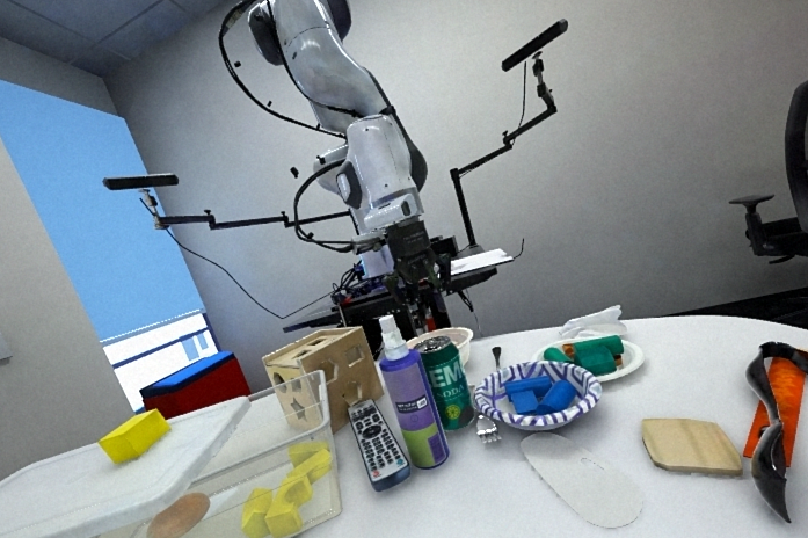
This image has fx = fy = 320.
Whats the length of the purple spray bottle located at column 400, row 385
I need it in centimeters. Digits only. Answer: 14.1
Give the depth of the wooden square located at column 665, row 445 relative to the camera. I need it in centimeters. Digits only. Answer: 30.9
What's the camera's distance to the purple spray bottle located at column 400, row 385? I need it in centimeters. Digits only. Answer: 36.5
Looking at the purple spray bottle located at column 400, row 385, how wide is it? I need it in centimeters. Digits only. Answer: 4.9
